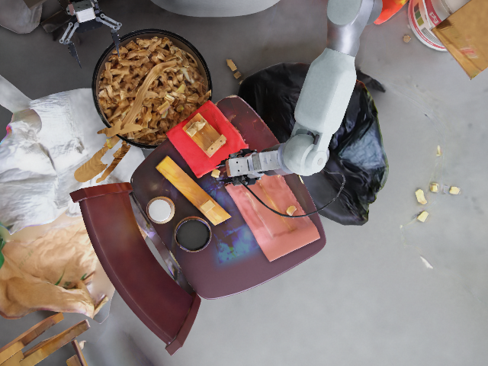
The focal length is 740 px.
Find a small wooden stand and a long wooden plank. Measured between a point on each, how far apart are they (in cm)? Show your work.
Small wooden stand: at (215, 142), depth ≈ 188.9 cm
Long wooden plank: at (209, 211), depth ≈ 195.4 cm
Offset in the image plane ≈ 18.0 cm
Depth offset = 195.4 − 188.9 = 6.5 cm
Straight-line distance = √(offset in the image plane² + depth offset²) = √(18.0² + 6.5²) = 19.1 cm
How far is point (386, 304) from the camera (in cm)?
243.9
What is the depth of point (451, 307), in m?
2.461
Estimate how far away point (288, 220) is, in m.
1.982
